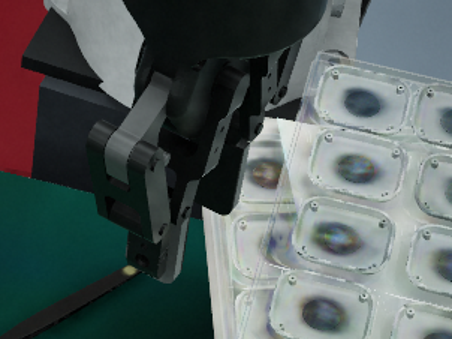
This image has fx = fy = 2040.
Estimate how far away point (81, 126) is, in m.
1.17
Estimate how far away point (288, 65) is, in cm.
79.2
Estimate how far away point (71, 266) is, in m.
1.06
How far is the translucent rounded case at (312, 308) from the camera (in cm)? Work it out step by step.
Actual span ≈ 4.2 cm
Edge pixels: (272, 298), (372, 323)
Span in the image = √((372 − 272)² + (323 − 298)²) = 103 px
Depth = focal length × actual span / span in the image = 2040 × 4.2 / 103 = 83.2 cm
